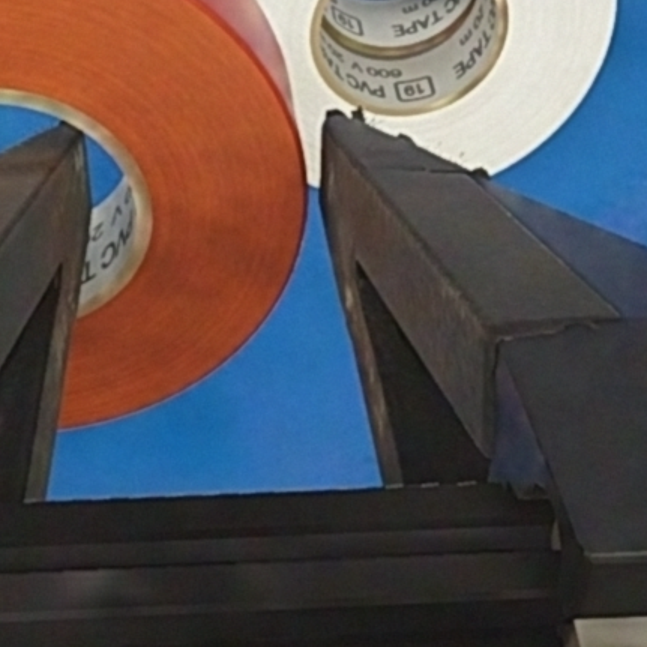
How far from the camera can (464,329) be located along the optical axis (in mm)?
98

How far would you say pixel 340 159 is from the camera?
146mm

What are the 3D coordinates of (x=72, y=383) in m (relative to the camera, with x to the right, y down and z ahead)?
(-0.033, 0.008, 0.170)

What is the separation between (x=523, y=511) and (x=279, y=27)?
0.479 ft

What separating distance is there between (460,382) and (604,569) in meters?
0.025

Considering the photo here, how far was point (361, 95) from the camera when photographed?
23.4cm

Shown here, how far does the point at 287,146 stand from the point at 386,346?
27mm

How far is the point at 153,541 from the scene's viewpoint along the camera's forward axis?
3.55 inches

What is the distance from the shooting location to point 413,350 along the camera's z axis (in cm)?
14.0

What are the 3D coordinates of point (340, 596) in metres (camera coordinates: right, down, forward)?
(0.001, 0.018, 0.086)

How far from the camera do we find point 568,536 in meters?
0.080

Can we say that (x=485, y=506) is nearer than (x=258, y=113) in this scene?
Yes

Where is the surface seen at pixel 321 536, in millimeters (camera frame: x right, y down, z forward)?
(0, 15, 92)

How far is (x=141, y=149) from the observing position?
147 mm

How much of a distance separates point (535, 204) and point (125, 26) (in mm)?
48

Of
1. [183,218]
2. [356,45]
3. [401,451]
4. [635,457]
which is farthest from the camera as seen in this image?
[356,45]

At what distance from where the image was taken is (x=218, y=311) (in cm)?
16.4

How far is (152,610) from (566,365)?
0.032 meters

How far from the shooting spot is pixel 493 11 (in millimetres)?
229

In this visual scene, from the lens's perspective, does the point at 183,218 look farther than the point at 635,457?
Yes

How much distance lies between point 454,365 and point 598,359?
1.5 centimetres

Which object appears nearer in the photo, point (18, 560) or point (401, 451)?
point (18, 560)

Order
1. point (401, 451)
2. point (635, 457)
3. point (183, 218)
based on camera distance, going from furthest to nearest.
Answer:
1. point (183, 218)
2. point (401, 451)
3. point (635, 457)
